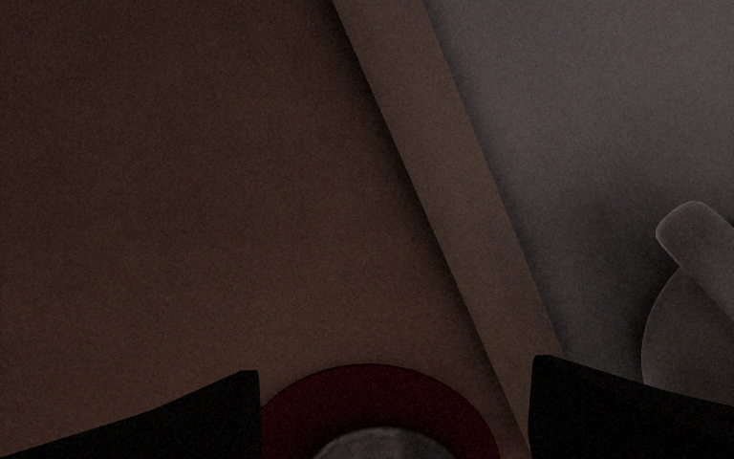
What's the camera depth reading for the spot at [446, 232], in meters? Digits only.
Answer: 0.213
distance from camera to the spot at [524, 355], in meters? Digits only.
Answer: 0.226
What distance is there between the spot at [293, 40] and the spot at [223, 328], in meters? Digits only.
Answer: 0.092
